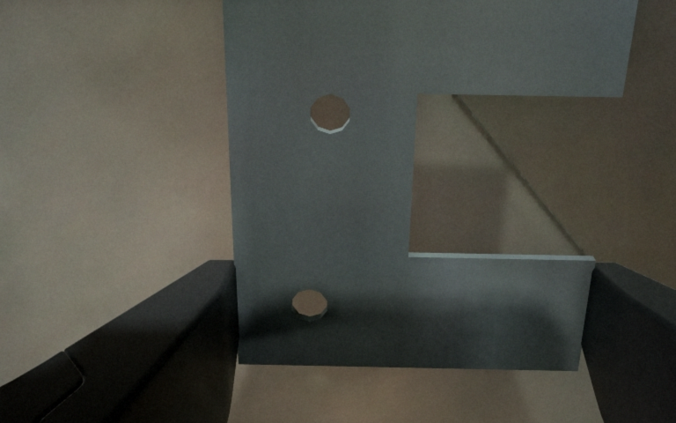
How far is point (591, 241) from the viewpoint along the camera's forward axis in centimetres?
16.7

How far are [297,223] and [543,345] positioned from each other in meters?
0.04

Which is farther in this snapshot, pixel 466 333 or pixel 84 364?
pixel 466 333

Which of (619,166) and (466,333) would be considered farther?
(619,166)

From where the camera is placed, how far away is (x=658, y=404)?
8.7 cm

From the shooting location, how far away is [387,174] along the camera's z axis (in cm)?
10.0

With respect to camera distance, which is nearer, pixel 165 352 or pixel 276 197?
pixel 165 352

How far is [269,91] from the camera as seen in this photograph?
0.315 feet

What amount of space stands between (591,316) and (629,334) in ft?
0.04

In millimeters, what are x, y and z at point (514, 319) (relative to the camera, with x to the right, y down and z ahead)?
(24, 15, 108)

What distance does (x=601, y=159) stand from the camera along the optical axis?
0.16 metres

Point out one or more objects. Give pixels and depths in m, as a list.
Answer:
- grey hinge leaf (291, 165): 0.100 m

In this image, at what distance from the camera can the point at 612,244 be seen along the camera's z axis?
167 mm

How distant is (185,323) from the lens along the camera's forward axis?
0.08 metres

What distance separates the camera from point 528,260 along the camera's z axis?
0.10 m

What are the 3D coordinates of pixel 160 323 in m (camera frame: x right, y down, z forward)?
(-0.019, 0.012, 0.083)

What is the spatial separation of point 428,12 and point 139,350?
0.05 meters

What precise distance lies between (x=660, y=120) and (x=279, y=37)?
0.312 ft
